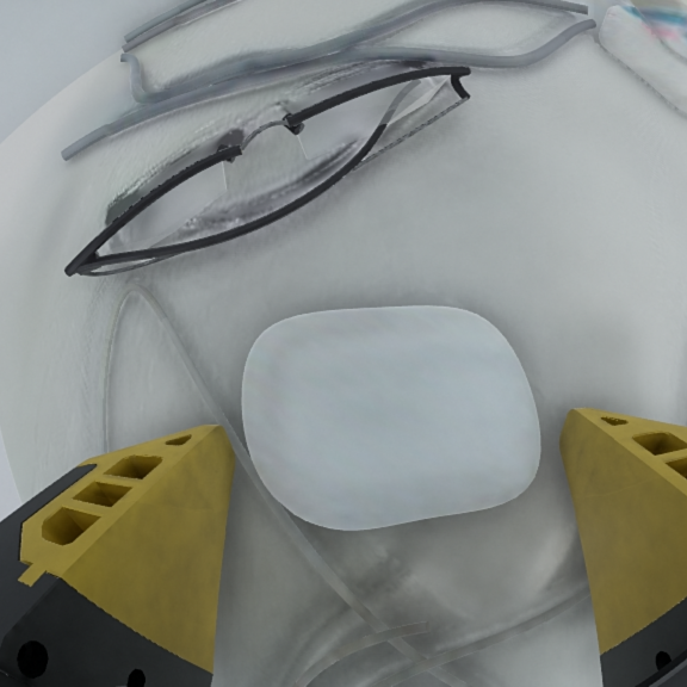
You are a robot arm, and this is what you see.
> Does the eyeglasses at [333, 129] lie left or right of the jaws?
left
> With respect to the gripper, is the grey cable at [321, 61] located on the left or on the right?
left
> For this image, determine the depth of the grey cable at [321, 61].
about 15.0 centimetres
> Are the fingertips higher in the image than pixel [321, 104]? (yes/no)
no
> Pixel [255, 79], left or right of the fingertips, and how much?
left 6.2 centimetres
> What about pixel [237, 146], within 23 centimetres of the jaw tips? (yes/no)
yes
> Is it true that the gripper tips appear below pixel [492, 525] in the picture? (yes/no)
no
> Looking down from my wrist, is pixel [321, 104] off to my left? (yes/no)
yes
